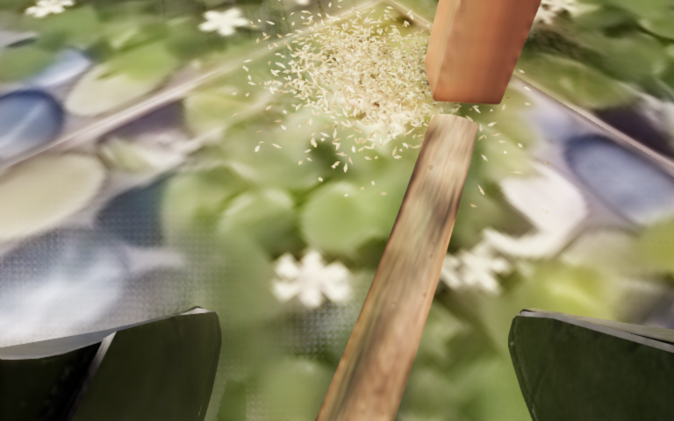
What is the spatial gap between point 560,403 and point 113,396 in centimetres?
7.9

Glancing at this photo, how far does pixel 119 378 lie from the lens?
69mm

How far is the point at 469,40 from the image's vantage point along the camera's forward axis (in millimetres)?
182

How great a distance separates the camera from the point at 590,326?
8.3 centimetres

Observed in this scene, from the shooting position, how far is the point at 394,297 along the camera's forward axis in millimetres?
143

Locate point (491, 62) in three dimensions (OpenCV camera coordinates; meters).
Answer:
(0.059, -0.057, 0.189)

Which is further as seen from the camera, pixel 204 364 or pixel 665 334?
pixel 204 364

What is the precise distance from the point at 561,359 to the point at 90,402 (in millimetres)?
80

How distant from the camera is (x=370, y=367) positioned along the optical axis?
13.1 centimetres

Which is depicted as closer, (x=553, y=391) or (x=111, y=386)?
(x=111, y=386)

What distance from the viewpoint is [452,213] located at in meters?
0.163

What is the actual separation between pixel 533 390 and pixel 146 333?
0.081m

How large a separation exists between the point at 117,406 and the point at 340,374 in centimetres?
7.2

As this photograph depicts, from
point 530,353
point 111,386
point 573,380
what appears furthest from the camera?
point 530,353

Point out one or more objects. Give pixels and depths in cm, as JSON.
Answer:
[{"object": "brown stick", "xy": [404, 279], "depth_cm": 14.7}]

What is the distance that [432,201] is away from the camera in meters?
0.164

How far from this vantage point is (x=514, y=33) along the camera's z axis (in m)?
0.180

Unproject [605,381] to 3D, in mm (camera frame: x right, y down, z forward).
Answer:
(43, 27, 79)
